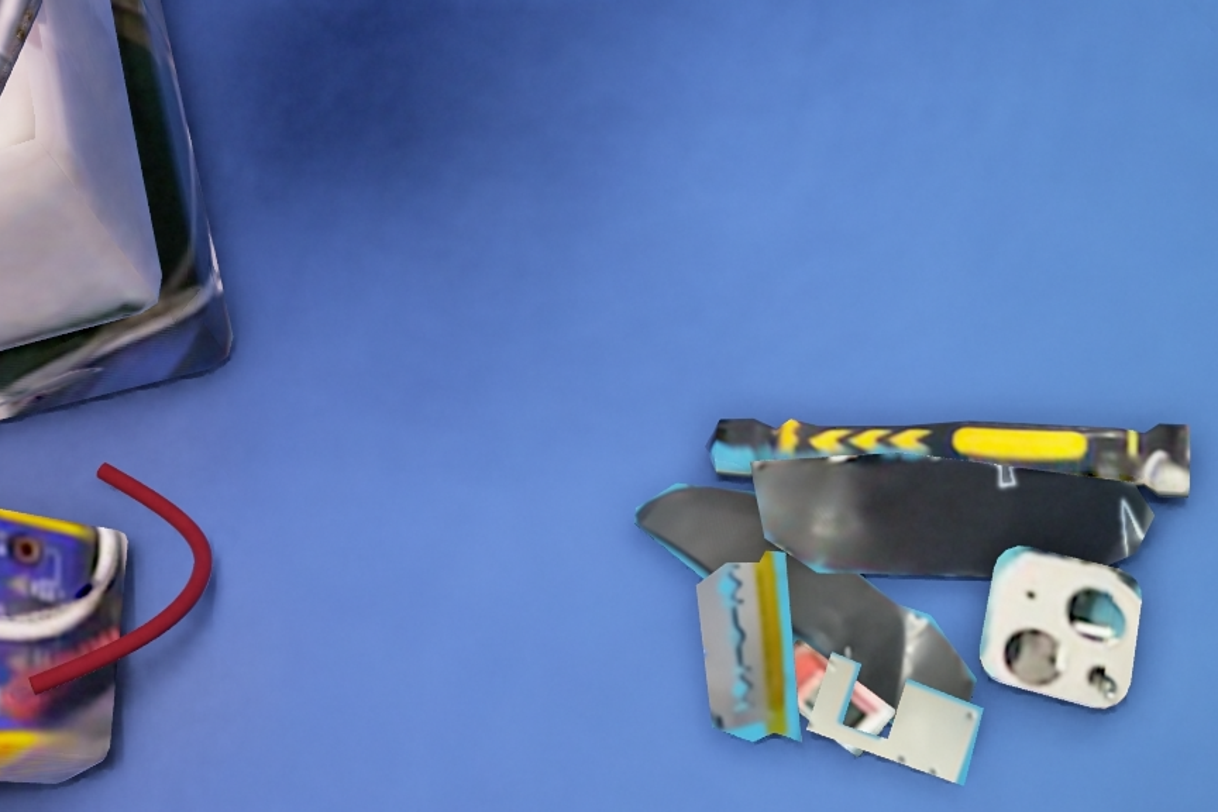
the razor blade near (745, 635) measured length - 4.5 cm
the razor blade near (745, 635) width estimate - 2.3 cm
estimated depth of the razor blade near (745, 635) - 53.3 cm
